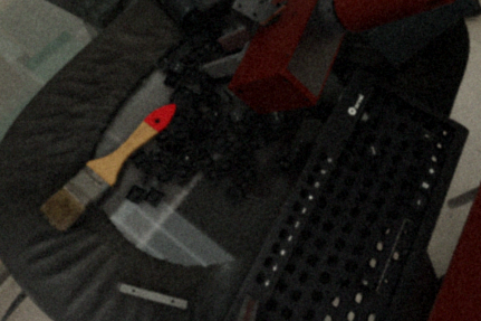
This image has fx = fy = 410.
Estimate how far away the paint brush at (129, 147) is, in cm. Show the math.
Real span ≈ 17.7 cm
Opposite edges: (51, 220), (176, 105)
Span in pixels = √((176 - 51)² + (220 - 105)²) = 170 px
Distance from the camera = focal length · real span / span in pixels = 410 · 17.7 / 170 = 42.7 cm
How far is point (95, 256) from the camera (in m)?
0.420
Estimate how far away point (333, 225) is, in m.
0.439
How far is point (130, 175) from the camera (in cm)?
45.9
